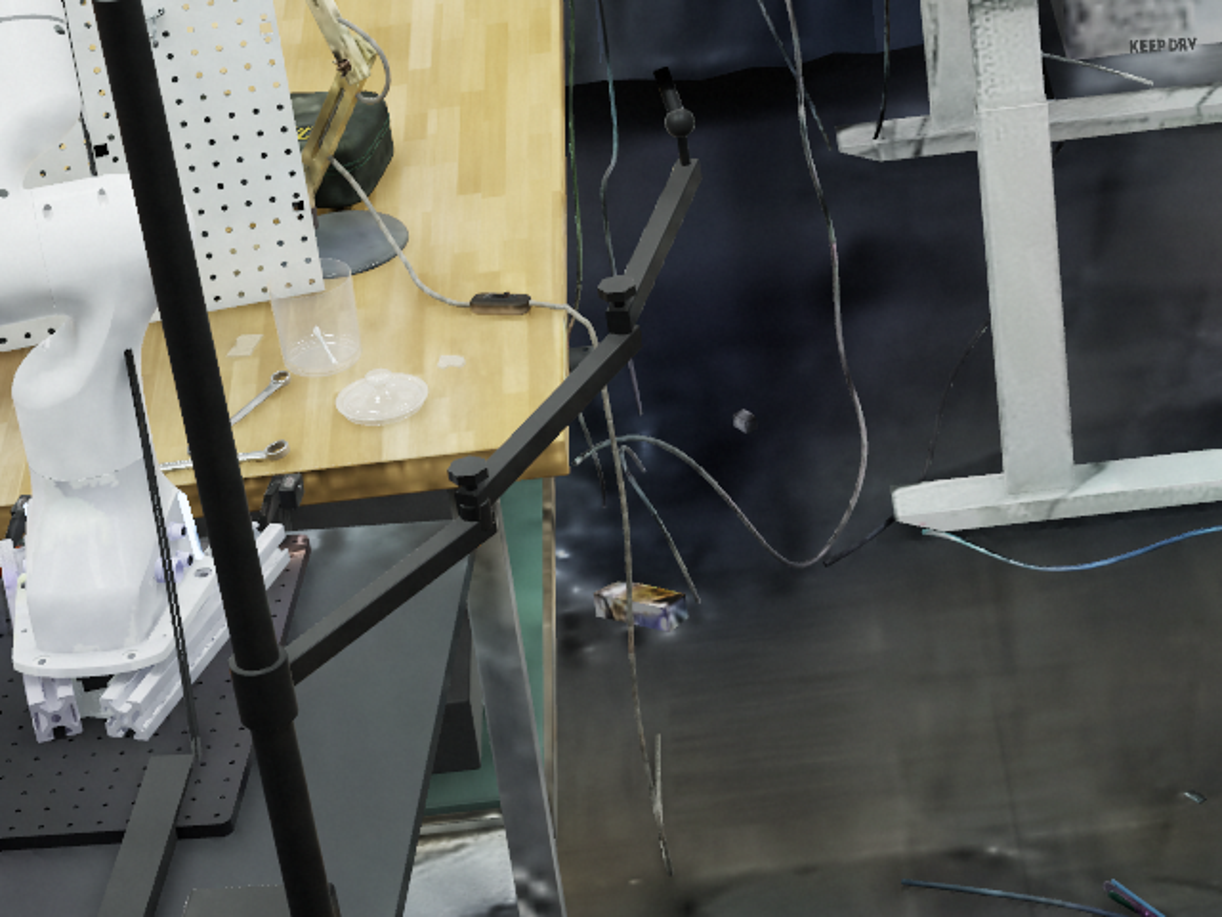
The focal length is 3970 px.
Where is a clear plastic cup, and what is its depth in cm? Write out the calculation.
Pixel: (310, 293)
Edges: (305, 259), (328, 376)
Span in pixels = sqrt((328 - 305)^2 + (376 - 259)^2) = 119 px
Physical span: about 12.6 cm
Depth = focal length * physical span / span in pixels = 3970 * 12.6 / 119 = 420.4 cm
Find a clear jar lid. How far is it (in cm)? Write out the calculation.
Pixel: (384, 405)
Edges: (336, 397), (425, 397)
Span in pixels = 425 - 336 = 89 px
Physical span: about 9.3 cm
Depth = focal length * physical span / span in pixels = 3970 * 9.3 / 89 = 414.8 cm
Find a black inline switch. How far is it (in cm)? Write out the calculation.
Pixel: (489, 298)
Edges: (469, 302), (528, 302)
Span in pixels = 528 - 469 = 59 px
Physical span: about 6.3 cm
Depth = focal length * physical span / span in pixels = 3970 * 6.3 / 59 = 423.9 cm
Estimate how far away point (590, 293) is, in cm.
574.0
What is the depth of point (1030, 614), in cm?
486.0
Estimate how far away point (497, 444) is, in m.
3.878
